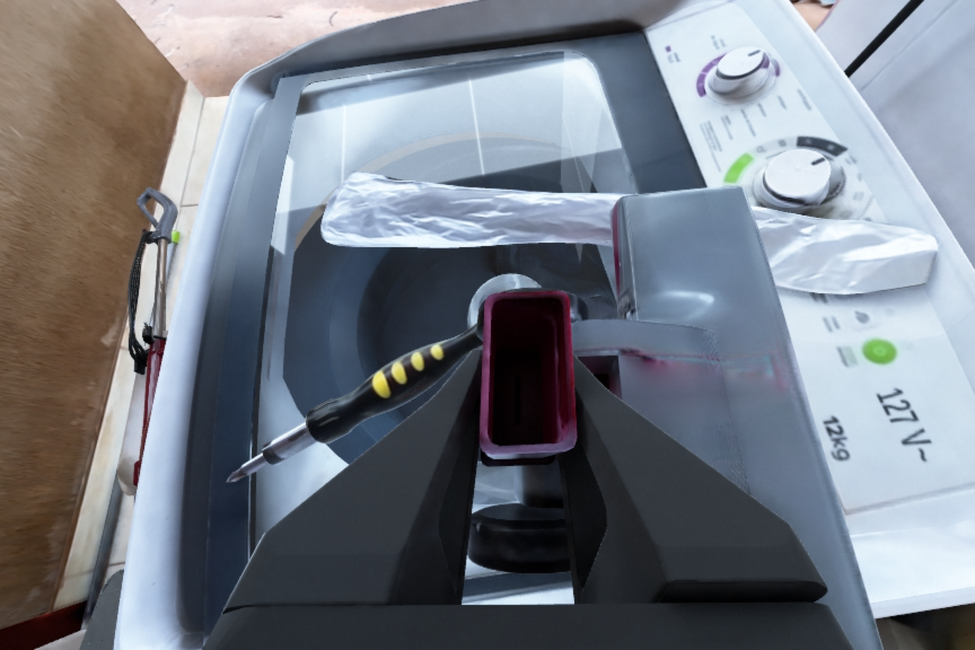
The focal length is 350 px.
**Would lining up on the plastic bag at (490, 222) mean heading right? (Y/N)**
N.

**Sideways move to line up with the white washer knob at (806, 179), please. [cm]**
Estimate: 23.8 cm right.

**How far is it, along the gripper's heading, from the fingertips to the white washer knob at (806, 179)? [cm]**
Roughly 21.0 cm ahead of the tips.

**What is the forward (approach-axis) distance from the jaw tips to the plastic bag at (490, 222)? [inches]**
8.7 in ahead.

